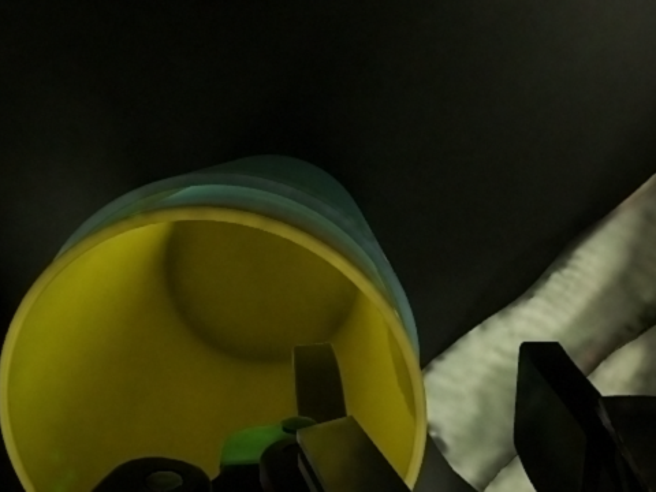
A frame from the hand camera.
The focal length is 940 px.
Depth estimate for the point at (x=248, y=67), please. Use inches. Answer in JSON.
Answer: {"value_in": 10.0}
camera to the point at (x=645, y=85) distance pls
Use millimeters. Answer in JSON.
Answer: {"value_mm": 251}
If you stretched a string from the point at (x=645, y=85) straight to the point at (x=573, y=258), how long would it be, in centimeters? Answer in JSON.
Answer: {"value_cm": 4.9}
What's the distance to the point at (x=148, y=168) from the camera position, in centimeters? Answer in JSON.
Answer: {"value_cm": 26.4}
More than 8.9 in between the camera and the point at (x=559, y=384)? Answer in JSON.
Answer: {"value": false}
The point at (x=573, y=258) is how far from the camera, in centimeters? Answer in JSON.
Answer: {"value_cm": 25.7}
